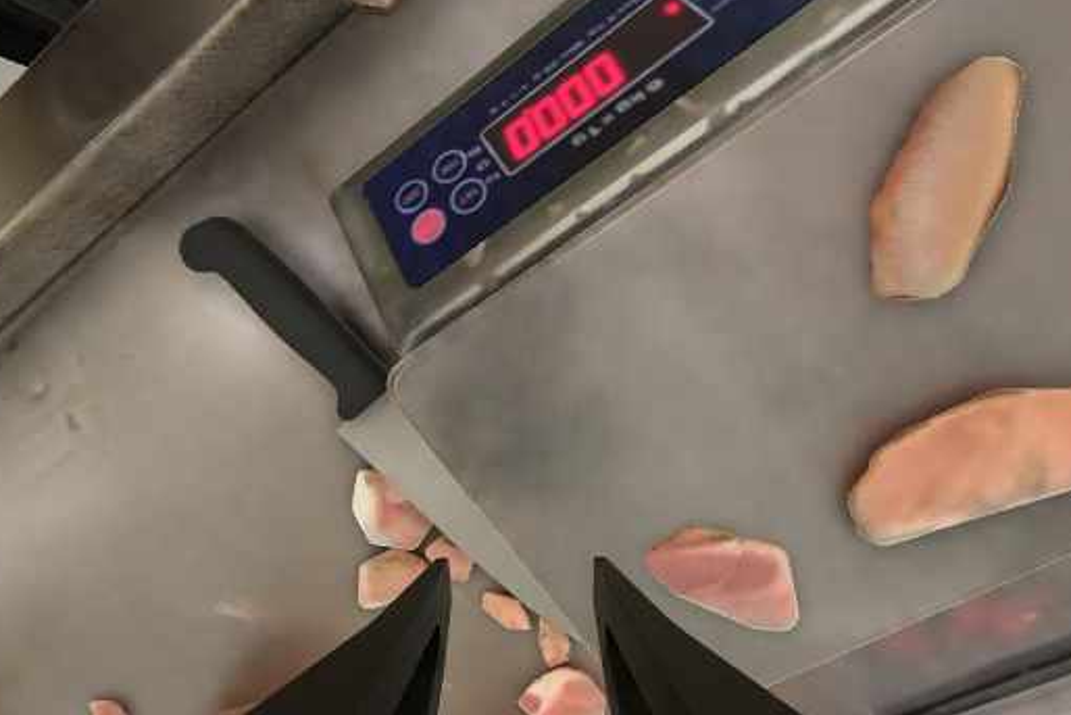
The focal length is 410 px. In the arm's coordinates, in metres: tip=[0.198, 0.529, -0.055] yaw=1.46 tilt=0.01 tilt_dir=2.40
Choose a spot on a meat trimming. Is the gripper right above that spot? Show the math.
Meat trimming: at (1044, 426)
Spot straight below the gripper: (520, 503)
Gap right in the image ≈ 0.151 m
Gap up in the image ≈ 0.028 m
Image right, in the arm's axes = (cos(yaw), sin(yaw)) = (cos(1.46), sin(1.46)) = (0.111, 0.994)
Image up, in the arm's axes = (-sin(yaw), cos(yaw)) = (-0.994, 0.111)
Move = gap right · image right + gap up · image up = 0.151 · (0.111, 0.994) + 0.028 · (-0.994, 0.111) = (-0.011, 0.153) m
Target = tip + move = (0.198, 0.529) + (-0.011, 0.153) = (0.187, 0.682) m
Length of the move = √((-0.011)² + 0.153²) = 0.153 m
Lined up (within 0.02 m)? 0.153 ≥ 0.02, so no
